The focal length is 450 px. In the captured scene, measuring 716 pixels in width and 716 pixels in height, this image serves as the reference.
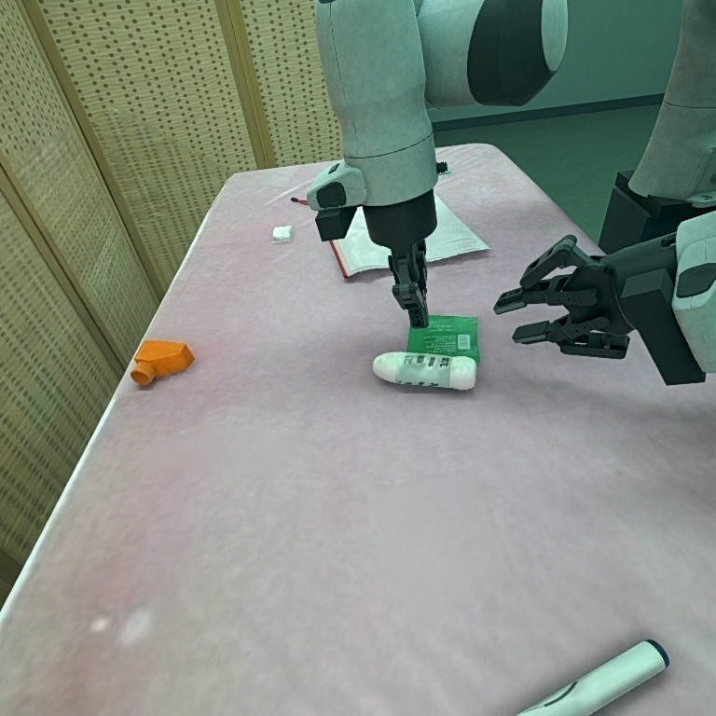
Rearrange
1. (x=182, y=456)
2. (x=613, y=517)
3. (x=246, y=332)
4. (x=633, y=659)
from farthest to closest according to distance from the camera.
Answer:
(x=246, y=332) > (x=182, y=456) > (x=613, y=517) > (x=633, y=659)

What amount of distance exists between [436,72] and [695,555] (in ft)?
1.490

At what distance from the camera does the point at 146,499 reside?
437 millimetres

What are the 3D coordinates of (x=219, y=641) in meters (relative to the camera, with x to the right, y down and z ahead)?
(-0.103, 0.211, 0.334)

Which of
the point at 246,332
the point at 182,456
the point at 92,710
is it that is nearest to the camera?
the point at 92,710

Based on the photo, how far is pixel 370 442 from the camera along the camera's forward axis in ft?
1.515

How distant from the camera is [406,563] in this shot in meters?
0.363

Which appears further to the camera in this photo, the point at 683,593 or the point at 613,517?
the point at 613,517

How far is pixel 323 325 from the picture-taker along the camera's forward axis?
627 mm

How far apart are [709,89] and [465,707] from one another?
862 mm

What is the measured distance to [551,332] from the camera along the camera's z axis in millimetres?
461

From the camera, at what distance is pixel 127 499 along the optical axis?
440 millimetres

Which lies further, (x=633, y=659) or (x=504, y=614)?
(x=504, y=614)

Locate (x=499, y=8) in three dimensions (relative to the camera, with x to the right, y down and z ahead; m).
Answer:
(0.110, -0.272, 0.349)

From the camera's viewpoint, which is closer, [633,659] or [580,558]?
[633,659]

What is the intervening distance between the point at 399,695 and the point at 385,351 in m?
0.359

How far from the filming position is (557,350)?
0.539 metres

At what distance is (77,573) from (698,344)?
1.701 ft

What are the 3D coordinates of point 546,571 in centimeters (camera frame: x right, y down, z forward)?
(14.6, 16.5, 34.8)

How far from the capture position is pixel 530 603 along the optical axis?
33.2cm

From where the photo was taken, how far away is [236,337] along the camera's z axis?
0.629 metres

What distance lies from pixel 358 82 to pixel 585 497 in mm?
399

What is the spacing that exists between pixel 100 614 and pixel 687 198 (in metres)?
0.972
